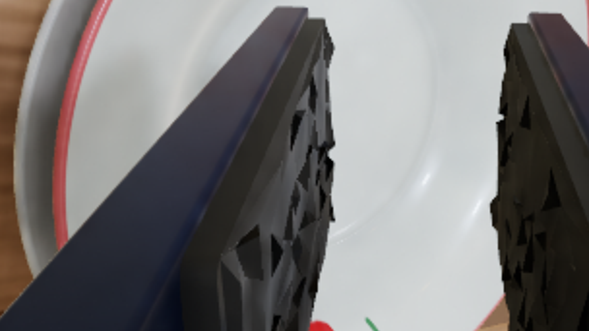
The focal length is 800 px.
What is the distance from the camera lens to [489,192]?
11.38 inches

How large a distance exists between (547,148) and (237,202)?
0.023 meters

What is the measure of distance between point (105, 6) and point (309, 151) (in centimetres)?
11.3

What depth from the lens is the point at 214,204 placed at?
4.8 centimetres

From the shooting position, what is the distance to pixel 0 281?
24.2cm

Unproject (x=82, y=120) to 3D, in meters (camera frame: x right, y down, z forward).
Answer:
(-0.045, -0.010, 0.180)

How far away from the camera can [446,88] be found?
284 mm

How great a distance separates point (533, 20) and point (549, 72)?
1.5 cm

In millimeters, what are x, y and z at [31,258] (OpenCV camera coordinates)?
(-60, 22, 197)

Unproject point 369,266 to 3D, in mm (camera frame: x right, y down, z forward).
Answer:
(27, 36, 283)

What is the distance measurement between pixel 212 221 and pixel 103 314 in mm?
10

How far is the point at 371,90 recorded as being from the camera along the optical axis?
263mm

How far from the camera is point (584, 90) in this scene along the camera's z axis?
0.200 ft

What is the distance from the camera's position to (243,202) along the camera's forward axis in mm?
48

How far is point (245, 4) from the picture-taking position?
22.8 cm

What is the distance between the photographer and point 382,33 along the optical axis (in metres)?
0.259
